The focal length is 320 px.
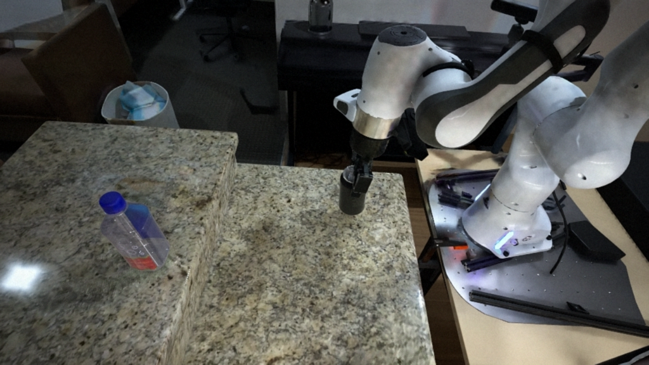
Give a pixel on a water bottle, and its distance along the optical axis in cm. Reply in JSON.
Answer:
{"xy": [151, 249], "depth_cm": 53.9}

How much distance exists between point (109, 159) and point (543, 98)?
94.3 cm

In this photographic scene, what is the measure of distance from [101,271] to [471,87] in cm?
68.4

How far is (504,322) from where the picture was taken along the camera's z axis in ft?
2.372

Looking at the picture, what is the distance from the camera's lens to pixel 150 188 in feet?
2.326

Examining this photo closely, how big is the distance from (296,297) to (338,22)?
1.711m

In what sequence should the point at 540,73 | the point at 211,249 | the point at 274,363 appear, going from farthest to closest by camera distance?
1. the point at 211,249
2. the point at 274,363
3. the point at 540,73

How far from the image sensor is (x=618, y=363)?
577 mm

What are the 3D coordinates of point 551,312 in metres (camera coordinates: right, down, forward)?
(0.507, 0.291, 0.714)

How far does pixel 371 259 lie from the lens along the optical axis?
75.5 cm

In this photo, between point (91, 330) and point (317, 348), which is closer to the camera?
point (91, 330)

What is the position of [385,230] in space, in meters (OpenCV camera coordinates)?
(0.155, 0.123, 0.810)

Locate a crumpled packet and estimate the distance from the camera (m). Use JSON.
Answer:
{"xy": [142, 99], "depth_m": 2.003}

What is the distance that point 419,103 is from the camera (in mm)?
491

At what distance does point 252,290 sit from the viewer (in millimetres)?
689

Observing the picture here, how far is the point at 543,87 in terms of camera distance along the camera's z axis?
619 millimetres

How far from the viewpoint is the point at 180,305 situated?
1.805 ft

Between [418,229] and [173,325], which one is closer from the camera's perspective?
[173,325]

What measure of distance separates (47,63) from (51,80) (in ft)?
0.292

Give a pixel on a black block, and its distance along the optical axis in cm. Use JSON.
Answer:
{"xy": [585, 246], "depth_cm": 82.6}
